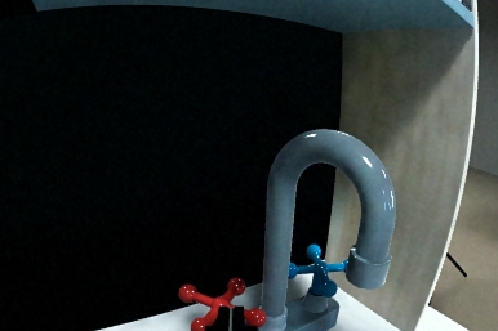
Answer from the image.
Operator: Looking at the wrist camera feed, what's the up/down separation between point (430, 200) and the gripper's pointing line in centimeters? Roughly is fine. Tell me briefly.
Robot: Offset is 7 centimeters up.
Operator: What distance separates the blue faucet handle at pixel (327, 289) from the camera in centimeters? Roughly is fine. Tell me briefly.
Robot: 20 centimeters or so.
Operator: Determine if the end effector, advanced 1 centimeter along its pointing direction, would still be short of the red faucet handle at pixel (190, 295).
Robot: Yes
